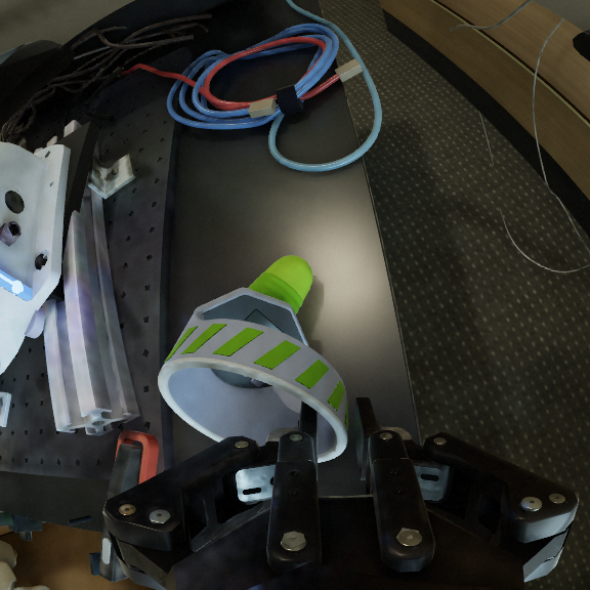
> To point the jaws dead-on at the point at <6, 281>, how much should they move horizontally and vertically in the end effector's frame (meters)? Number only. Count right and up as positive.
[-0.219, 0.059]
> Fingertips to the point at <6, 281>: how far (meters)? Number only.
0.231
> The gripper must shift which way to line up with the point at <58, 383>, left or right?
left
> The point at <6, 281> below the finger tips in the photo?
nope
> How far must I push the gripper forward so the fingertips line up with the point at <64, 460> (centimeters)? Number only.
6.3
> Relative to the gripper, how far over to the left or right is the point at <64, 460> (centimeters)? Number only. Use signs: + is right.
-20.9
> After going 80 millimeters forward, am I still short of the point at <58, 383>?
nope
